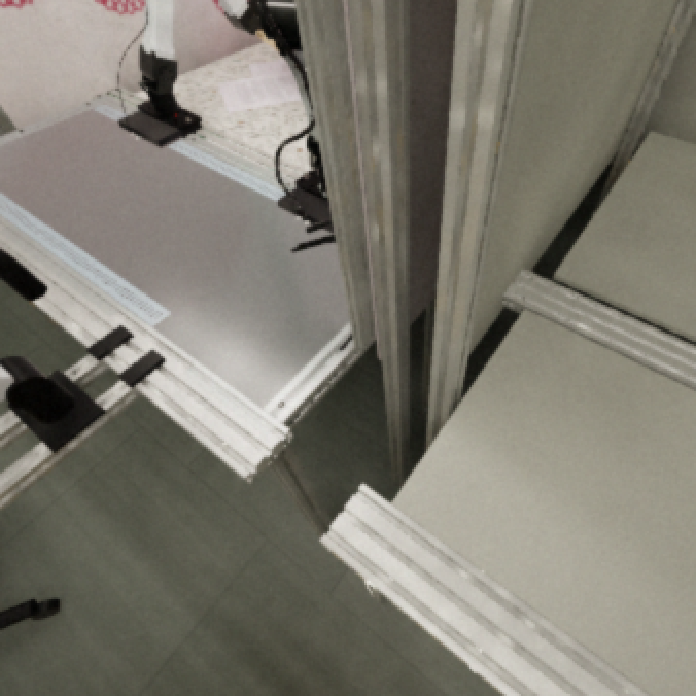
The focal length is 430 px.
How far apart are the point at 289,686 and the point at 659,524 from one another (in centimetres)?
100.0

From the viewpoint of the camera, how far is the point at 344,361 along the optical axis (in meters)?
0.77

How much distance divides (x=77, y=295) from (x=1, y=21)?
84.1 cm

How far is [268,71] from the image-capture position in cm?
144.1

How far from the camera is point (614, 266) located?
0.79 m

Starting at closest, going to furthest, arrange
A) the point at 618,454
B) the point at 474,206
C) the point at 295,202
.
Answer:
the point at 474,206 < the point at 618,454 < the point at 295,202

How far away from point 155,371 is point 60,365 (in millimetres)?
1252

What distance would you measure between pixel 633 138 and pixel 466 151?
1.15 metres

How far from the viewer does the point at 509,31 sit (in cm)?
25.1

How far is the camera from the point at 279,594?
1280 mm

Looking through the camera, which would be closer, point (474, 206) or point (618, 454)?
point (474, 206)

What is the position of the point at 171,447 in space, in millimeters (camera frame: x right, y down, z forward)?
(-525, 301, 1573)

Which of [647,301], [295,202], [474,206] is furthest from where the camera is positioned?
[295,202]

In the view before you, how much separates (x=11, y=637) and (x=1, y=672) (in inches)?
2.75

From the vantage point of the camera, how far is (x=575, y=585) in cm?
52.3

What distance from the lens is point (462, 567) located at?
55.8 cm

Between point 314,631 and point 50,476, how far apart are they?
956mm

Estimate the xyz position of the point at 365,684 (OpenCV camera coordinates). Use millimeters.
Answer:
(75, 800, 1137)

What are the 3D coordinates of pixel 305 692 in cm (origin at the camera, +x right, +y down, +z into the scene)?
(-6.7, 81.0, 115.3)

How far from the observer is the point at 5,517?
60.08 inches

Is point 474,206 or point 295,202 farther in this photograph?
point 295,202

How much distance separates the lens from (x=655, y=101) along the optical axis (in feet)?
3.29
